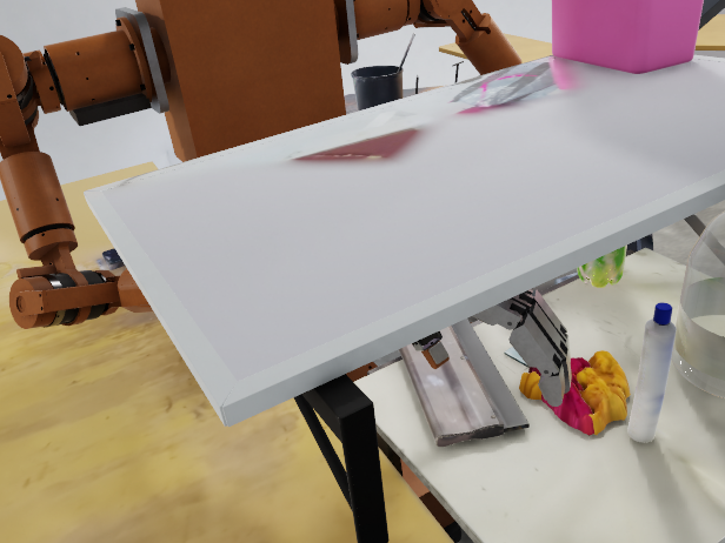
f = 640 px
From the viewpoint of this photo, the white rectangular board at column 239, row 288 is 0.41m away.
The distance from the camera to the yellow cloth at column 605, row 395 is 0.88m.
The distance of the white rectangular board at column 239, row 288 from the yellow cloth at column 605, row 395 is about 0.64m.
The spot at pixel column 328, row 5 lies at roughly 1.09m from the camera.
The distance separating the spot at pixel column 328, row 5 and the spot at pixel column 472, row 88 is roughly 0.46m.
Going straight from the spot at pixel column 573, row 106 to the spot at pixel column 704, row 108 covers 0.11m.
